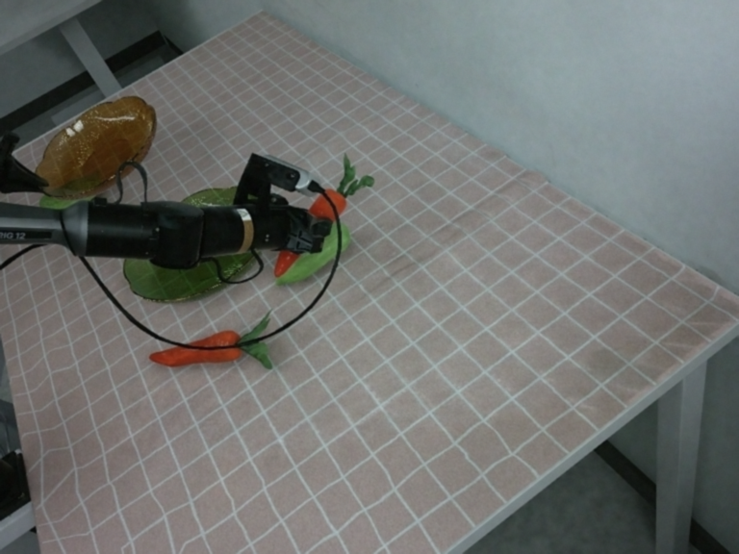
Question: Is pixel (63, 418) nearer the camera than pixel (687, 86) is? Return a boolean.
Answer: false

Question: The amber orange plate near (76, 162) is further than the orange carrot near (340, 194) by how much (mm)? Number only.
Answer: 358

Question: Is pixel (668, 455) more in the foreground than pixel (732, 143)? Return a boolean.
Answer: false

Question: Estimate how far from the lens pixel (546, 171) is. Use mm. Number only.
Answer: 926

